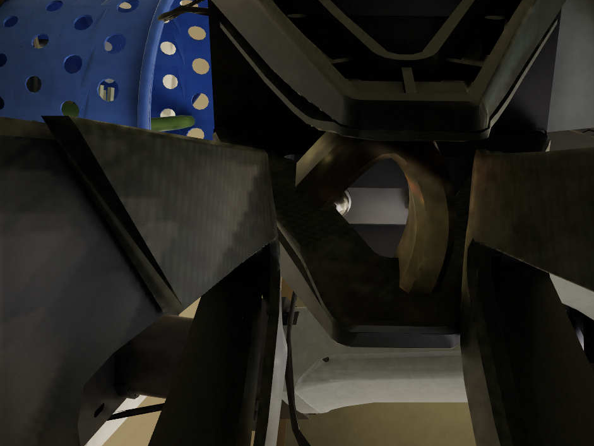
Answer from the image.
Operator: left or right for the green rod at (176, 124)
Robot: left
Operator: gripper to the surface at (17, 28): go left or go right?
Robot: left
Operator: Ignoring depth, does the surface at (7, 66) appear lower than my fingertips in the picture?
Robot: no
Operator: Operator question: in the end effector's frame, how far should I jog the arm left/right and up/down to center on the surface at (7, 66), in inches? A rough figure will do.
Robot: 7 in to the left and 2 in down
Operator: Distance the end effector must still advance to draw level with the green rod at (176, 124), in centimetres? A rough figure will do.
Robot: 39 cm
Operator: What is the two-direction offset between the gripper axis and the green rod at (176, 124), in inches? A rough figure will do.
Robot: 4 in to the left and 5 in down
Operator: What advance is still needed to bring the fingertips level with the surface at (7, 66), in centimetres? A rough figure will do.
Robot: 31 cm
